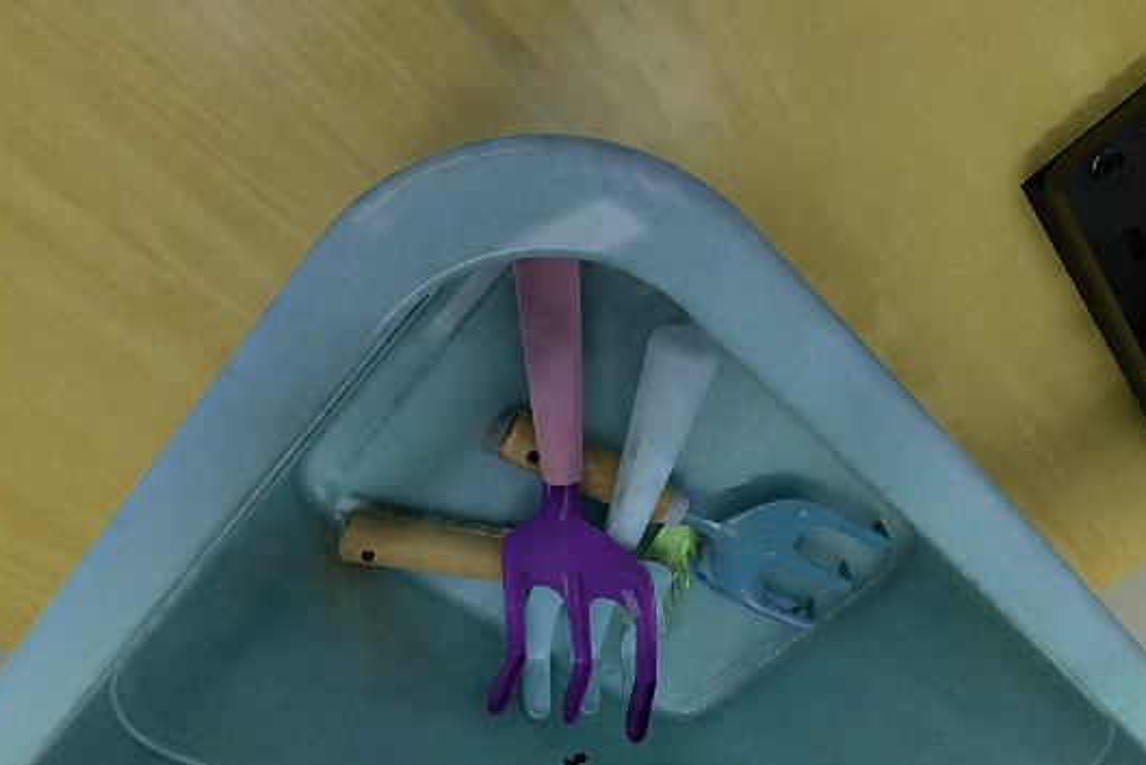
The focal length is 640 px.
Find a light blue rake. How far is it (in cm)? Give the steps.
Location: (674, 402)
Opposite edges: (628, 424), (681, 448)
Size in the image = sqrt((681 - 628)^2 + (448 - 424)^2) = 58 px
Real size: about 2.2 cm
Depth = focal length * real size / size in the image = 640 * 2.2 / 58 = 24.3 cm
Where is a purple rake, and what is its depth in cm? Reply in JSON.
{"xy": [547, 540], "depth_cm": 27.8}
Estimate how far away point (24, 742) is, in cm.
11.5
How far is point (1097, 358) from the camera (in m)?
0.301
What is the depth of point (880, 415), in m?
0.099
